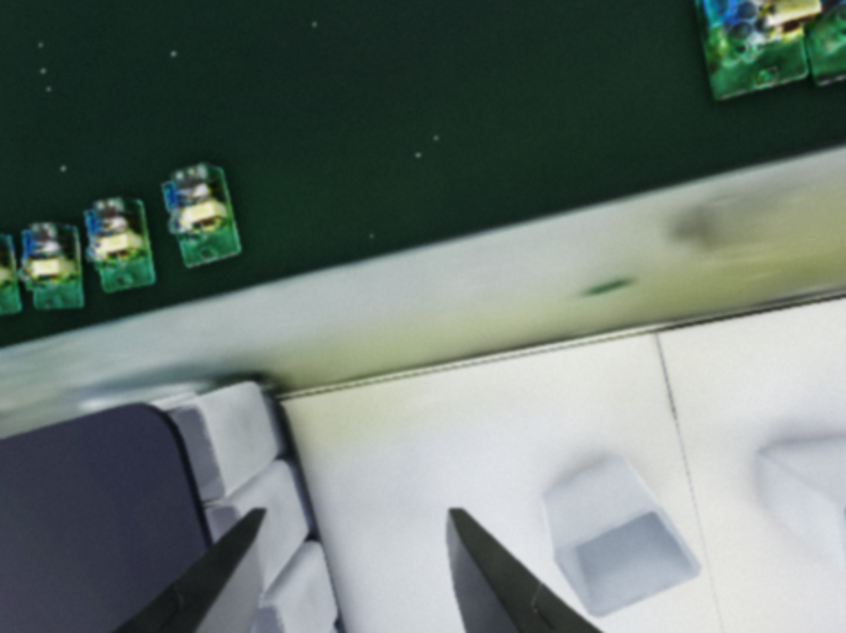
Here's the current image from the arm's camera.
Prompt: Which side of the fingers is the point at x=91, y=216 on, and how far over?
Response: left 5 inches

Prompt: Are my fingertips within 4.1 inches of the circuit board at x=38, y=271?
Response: no

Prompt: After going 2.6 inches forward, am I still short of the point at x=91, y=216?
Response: yes

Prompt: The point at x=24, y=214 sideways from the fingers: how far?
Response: left 7 inches

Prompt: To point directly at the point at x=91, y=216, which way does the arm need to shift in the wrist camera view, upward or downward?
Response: up

